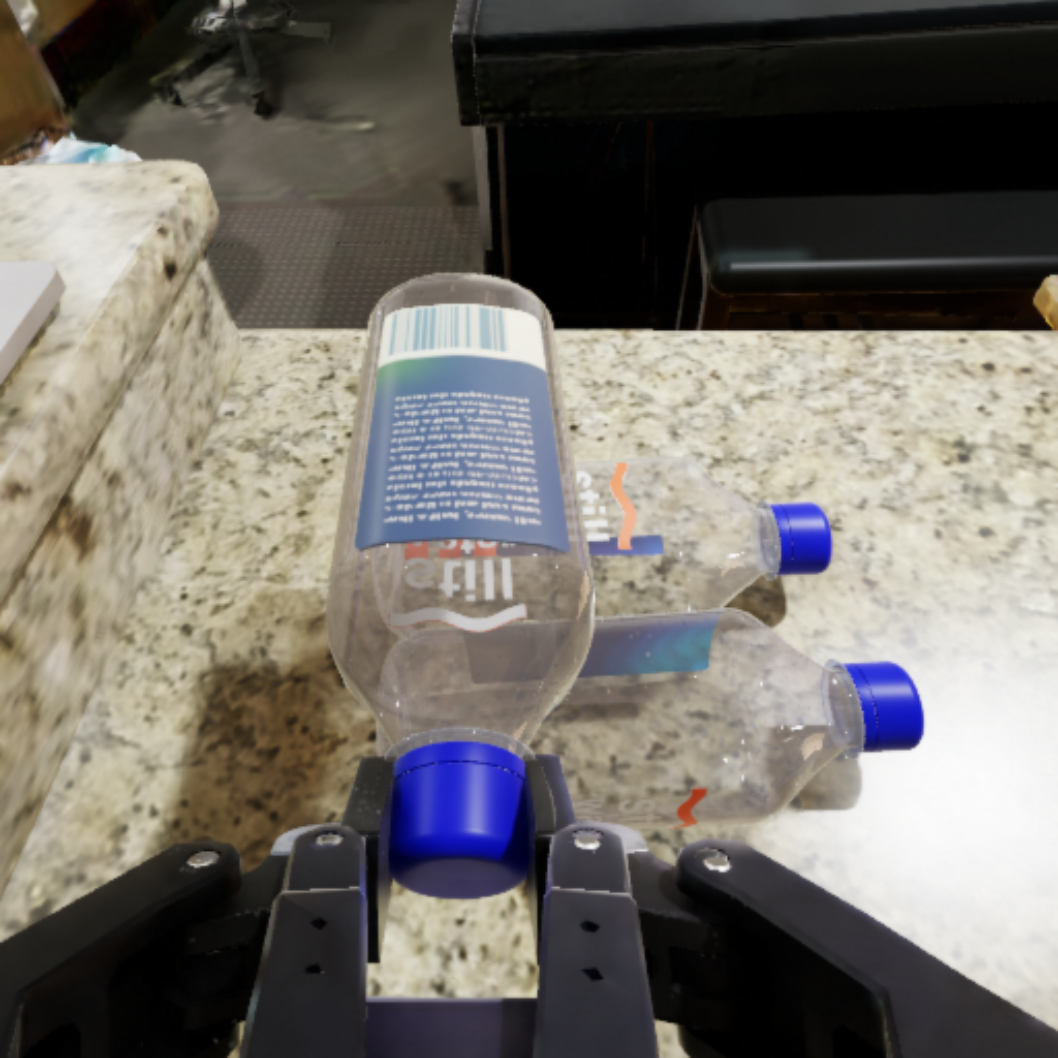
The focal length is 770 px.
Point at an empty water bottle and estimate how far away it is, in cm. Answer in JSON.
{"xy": [472, 441], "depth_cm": 19.2}
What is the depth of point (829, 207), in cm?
117.0
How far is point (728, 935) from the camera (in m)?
0.110
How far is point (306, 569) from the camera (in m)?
0.365
